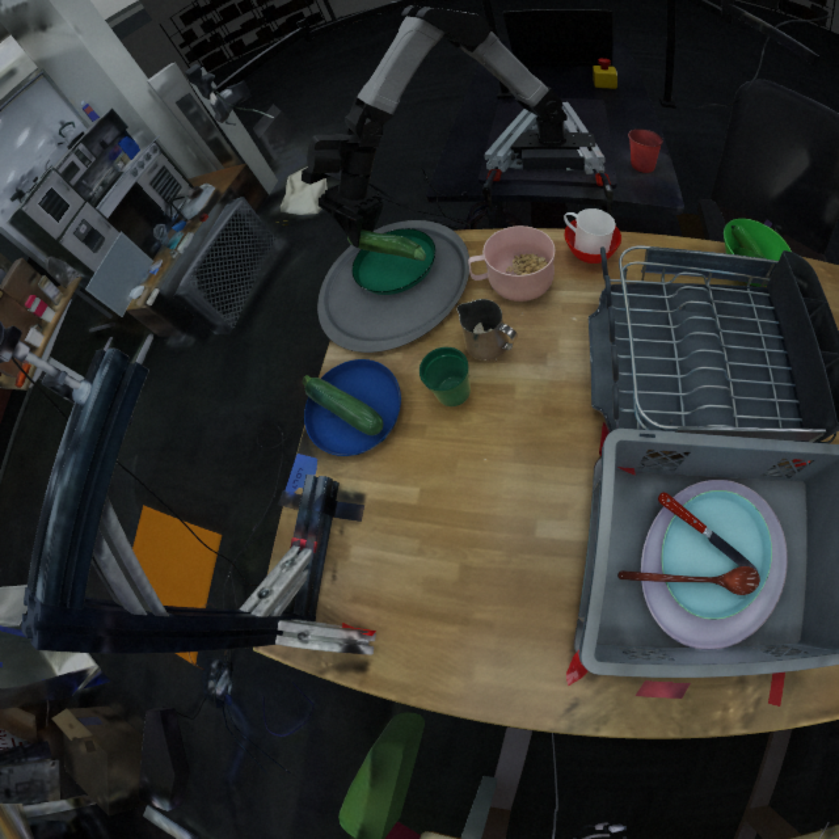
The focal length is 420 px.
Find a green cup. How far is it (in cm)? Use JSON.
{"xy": [434, 370], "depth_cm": 67.4}
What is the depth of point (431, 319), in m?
0.764
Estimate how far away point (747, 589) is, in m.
0.431
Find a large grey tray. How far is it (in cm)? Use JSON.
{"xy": [447, 279], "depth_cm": 79.2}
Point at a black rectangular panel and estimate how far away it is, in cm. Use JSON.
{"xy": [569, 36], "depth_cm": 89.1}
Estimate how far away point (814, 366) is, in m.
0.404
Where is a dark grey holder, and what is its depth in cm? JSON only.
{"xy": [795, 292], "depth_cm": 44.0}
